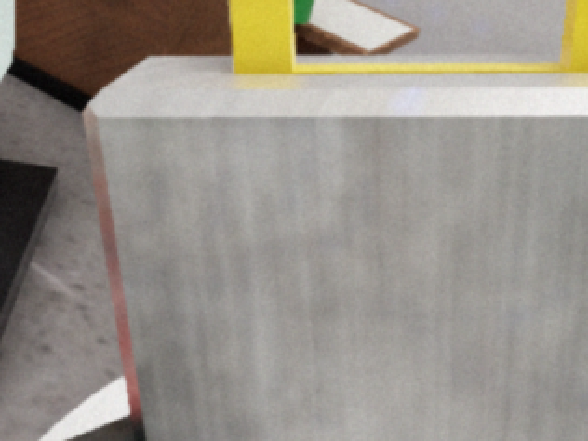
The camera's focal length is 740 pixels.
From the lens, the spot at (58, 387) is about 8.4 in away.
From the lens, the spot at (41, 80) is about 13.5 in away.
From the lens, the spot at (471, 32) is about 22.4 in away.
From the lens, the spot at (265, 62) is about 2.2 in away.
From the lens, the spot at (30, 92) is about 13.5 in away.
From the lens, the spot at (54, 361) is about 8.7 in away.
